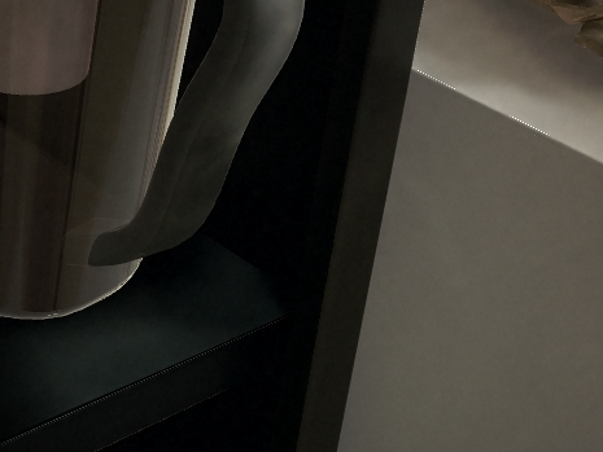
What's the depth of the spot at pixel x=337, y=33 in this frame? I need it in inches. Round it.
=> About 23 in.
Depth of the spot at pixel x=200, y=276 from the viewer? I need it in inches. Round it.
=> About 25 in.
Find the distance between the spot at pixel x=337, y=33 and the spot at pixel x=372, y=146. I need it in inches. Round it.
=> About 2 in.
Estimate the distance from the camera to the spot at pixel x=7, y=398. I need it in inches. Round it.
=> About 22 in.
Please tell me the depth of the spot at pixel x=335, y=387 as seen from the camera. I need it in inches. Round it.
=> About 25 in.
